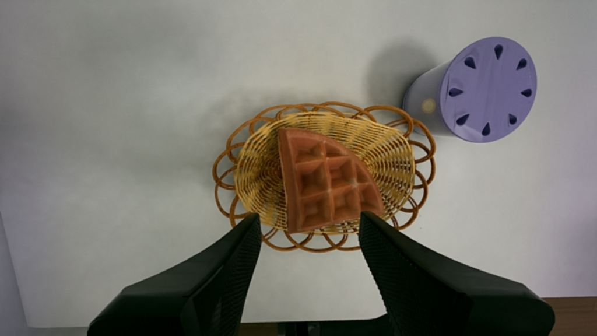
Question: Say whether the reddish brown waffle @ 319,202 is less than 20 millimeters from the pincer tips. (Y/N)
Answer: N

Question: What's the lateral misalignment of the yellow wicker basket @ 270,148 relative to the jaws?
Answer: left 33 millimeters

Question: how much further does the gripper need to advance to be level with the yellow wicker basket @ 270,148
Answer: 71 millimeters

Question: I need to point straight at the spot at 137,275. How much left/right, how much up/down?
Answer: left 180 millimeters, then down 104 millimeters

Question: Moving forward 40 millimeters along where it's aimed, does the hand stay short of the spot at 319,260? (Y/N)
Answer: Y

Question: In the gripper's own coordinates, how far up or down is the yellow wicker basket @ 270,148 from its approach axis?
Answer: up 31 millimeters

Question: what's the in-plane offset to the spot at 431,142 from the tool tip's line
Answer: right 98 millimeters, then up 41 millimeters

